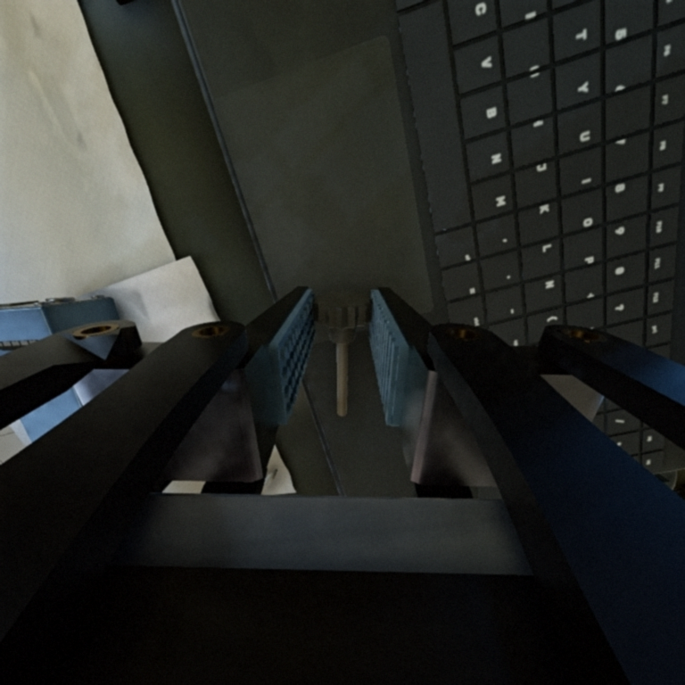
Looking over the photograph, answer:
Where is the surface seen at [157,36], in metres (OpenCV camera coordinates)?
(-0.102, -0.168, 0.139)

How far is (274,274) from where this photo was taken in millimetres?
138

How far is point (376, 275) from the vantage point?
0.136 m

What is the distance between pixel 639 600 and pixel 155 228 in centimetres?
21.7

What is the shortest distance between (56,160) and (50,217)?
0.112ft

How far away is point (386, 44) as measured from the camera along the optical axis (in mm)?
110

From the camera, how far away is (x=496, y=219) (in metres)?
0.127

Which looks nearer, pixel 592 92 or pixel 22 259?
pixel 592 92

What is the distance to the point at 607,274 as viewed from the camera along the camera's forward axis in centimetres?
13.2

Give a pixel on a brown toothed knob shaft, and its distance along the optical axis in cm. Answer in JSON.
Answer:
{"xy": [357, 311], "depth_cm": 9.4}

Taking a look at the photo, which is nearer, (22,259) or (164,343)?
(164,343)

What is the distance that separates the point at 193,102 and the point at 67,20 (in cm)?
7.1

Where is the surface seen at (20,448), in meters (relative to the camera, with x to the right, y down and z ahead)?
(-1.461, 0.480, 1.150)

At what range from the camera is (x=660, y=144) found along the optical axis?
0.116 m

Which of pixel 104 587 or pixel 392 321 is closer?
pixel 104 587

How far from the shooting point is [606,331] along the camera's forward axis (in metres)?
0.140

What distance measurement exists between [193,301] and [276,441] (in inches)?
4.88

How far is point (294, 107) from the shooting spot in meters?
0.117
